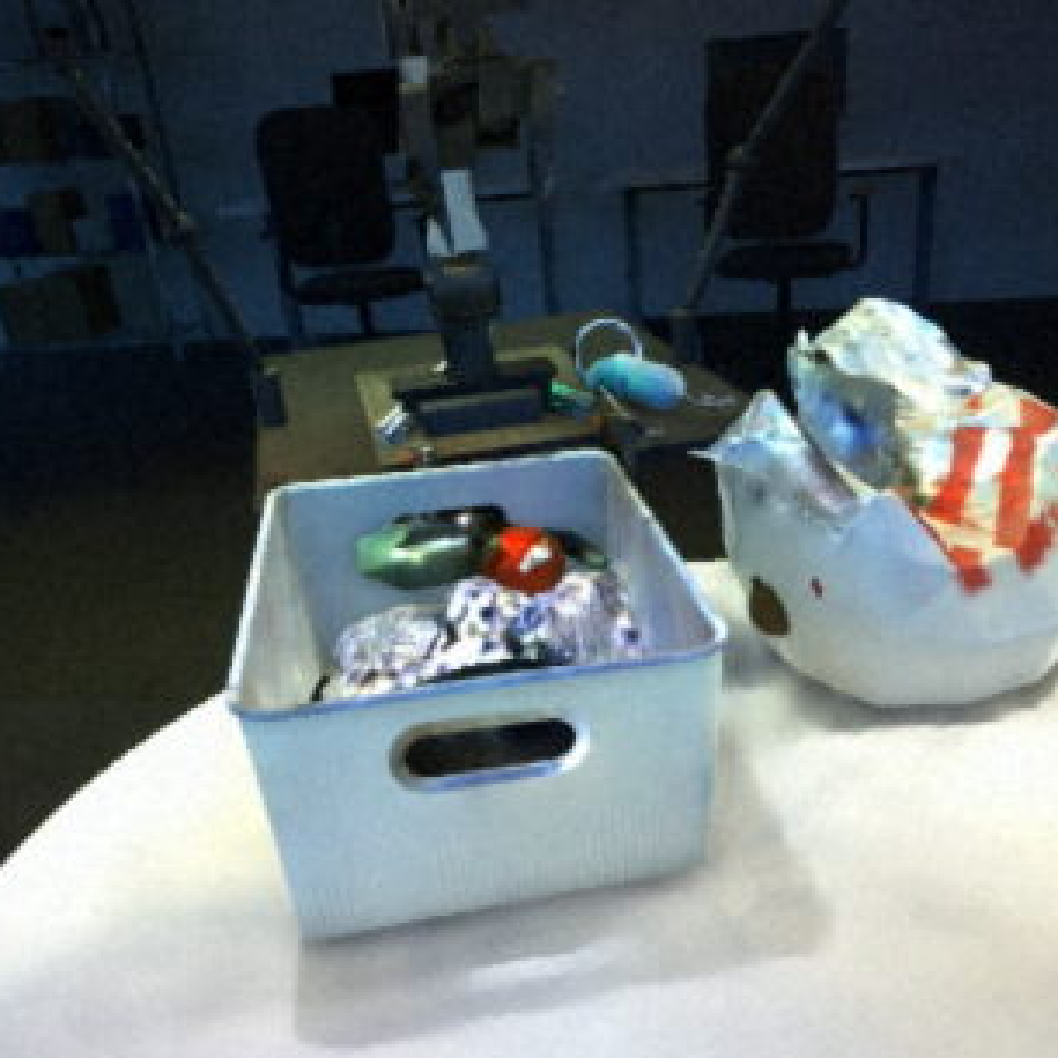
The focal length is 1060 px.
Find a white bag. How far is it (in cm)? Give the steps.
Location: (948, 508)
Opposite edges: (784, 656), (1024, 392)
Apparent span = sqrt((1024 - 784)^2 + (656 - 392)^2) = 357 px
Real span: about 30.7 cm
Distance from the camera = focal length * real span / apparent span = 1060 * 30.7 / 357 = 91.2 cm
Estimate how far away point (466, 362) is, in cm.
124.8
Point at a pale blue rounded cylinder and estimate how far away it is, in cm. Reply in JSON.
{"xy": [646, 383], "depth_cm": 128.9}
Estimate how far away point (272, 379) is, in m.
1.357
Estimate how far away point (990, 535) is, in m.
0.805
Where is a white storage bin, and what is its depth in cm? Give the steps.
Location: (431, 834)
Opposite edges: (239, 724), (727, 632)
Apparent span = sqrt((727 - 239)^2 + (724 - 632)^2) = 497 px
Real span: about 29.0 cm
Distance from the camera = focal length * real span / apparent span = 1060 * 29.0 / 497 = 61.9 cm
